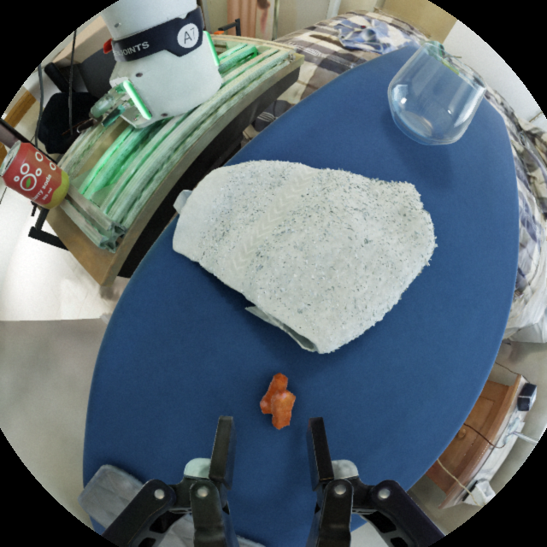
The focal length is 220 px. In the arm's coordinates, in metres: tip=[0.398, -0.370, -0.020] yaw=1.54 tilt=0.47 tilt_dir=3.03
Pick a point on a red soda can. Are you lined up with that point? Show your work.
Red soda can: pixel (44, 190)
Where the gripper would land: (270, 407)
Offset right in the image ≈ -0.309 m
Offset up in the image ≈ 0.202 m
Image right, in the arm's axes = (cos(yaw), sin(yaw)) = (cos(1.54), sin(1.54)) = (0.031, 1.000)
Image up, in the arm's axes = (-sin(yaw), cos(yaw)) = (-1.000, 0.031)
Move = offset right * image right + offset up * image up = -0.309 * (0.031, 1.000) + 0.202 * (-1.000, 0.031) = (-0.212, -0.303) m
Goal = tip + move = (0.398, -0.370) + (-0.212, -0.303) = (0.186, -0.673) m
Distance to move = sqrt((-0.212)^2 + (-0.303)^2) = 0.370 m
Lined up (within 0.02 m)? 0.370 >= 0.02, so no
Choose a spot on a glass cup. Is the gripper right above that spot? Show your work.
Glass cup: pixel (439, 111)
Where the gripper would land: (270, 407)
Offset right in the image ≈ 0.143 m
Offset up in the image ≈ 0.223 m
Image right, in the arm's axes = (cos(yaw), sin(yaw)) = (cos(1.54), sin(1.54)) = (0.031, 1.000)
Image up, in the arm's axes = (-sin(yaw), cos(yaw)) = (-1.000, 0.031)
Move = offset right * image right + offset up * image up = 0.143 * (0.031, 1.000) + 0.223 * (-1.000, 0.031) = (-0.219, 0.150) m
Goal = tip + move = (0.398, -0.370) + (-0.219, 0.150) = (0.179, -0.220) m
Distance to move = sqrt((-0.219)^2 + 0.150^2) = 0.265 m
Lined up (within 0.02 m)? 0.265 >= 0.02, so no
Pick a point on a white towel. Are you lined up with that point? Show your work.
White towel: pixel (330, 232)
Where the gripper would land: (270, 407)
Offset right in the image ≈ 0.026 m
Offset up in the image ≈ 0.100 m
Image right, in the arm's axes = (cos(yaw), sin(yaw)) = (cos(1.54), sin(1.54)) = (0.031, 1.000)
Image up, in the arm's axes = (-sin(yaw), cos(yaw)) = (-1.000, 0.031)
Move = offset right * image right + offset up * image up = 0.026 * (0.031, 1.000) + 0.100 * (-1.000, 0.031) = (-0.099, 0.029) m
Goal = tip + move = (0.398, -0.370) + (-0.099, 0.029) = (0.299, -0.341) m
Distance to move = sqrt((-0.099)^2 + 0.029^2) = 0.103 m
Lined up (within 0.02 m)? 0.103 >= 0.02, so no
